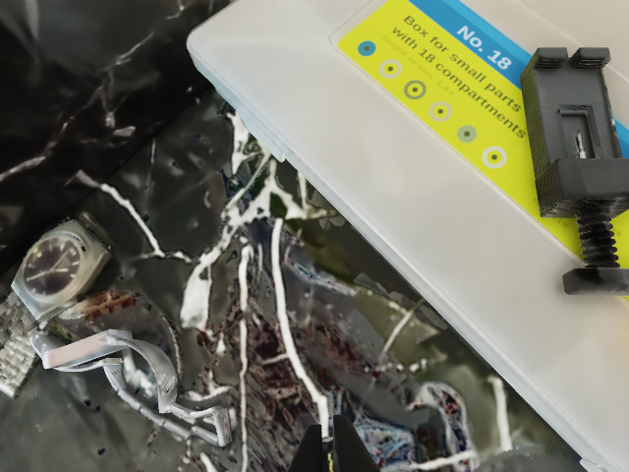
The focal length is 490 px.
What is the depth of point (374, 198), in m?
0.17
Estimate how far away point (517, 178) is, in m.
0.17
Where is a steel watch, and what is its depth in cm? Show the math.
Pixel: (58, 256)
Endpoints: (20, 266), (65, 308)
Size in the image = √((65 − 20)² + (308 − 266)²) = 62 px
Actual size ≈ 2.9 cm
Distance = focal length × actual size ÷ size in the image = 490 × 2.9 ÷ 62 = 22.9 cm
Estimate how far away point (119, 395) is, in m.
0.21
